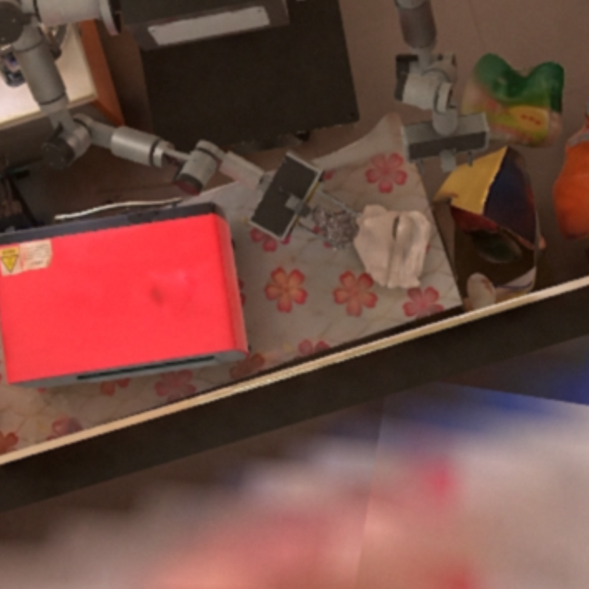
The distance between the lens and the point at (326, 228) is 3.15 m.
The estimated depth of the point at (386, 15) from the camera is 4.24 m.
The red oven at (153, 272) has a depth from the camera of 3.18 m.
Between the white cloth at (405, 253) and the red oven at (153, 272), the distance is 0.58 m.
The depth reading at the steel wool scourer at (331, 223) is 3.15 m.
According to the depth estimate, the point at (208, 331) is 3.17 m from the camera.
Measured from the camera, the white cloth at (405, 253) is 3.44 m away.
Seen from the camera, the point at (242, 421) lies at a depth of 4.21 m.
